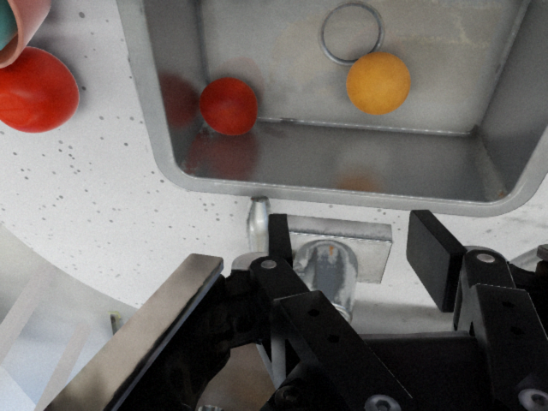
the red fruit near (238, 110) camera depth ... 299 mm
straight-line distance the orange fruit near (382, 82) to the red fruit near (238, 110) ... 99 mm
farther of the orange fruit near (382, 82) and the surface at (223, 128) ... the surface at (223, 128)
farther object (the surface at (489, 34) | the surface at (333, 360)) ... the surface at (489, 34)
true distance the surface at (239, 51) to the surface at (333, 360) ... 268 mm
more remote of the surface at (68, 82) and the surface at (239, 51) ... the surface at (239, 51)
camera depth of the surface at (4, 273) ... 1494 mm
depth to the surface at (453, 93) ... 306 mm
